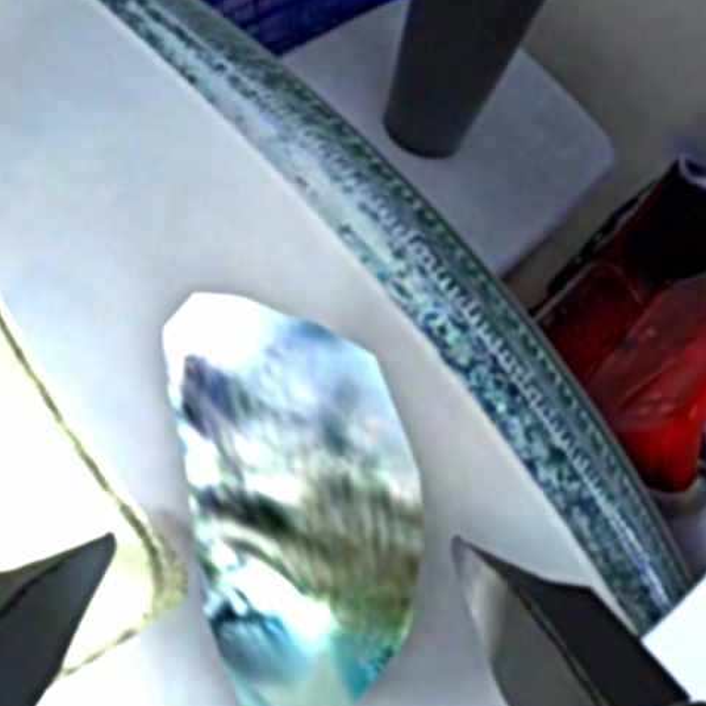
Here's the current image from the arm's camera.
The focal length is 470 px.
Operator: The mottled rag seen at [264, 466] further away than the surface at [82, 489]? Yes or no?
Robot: no
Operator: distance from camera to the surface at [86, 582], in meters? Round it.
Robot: 0.07 meters
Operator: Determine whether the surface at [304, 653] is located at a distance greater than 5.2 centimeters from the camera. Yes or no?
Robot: yes
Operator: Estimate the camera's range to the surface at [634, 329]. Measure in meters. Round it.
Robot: 0.62 meters
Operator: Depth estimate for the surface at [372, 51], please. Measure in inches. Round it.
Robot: 25 inches
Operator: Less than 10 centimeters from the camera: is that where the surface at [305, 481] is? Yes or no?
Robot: yes
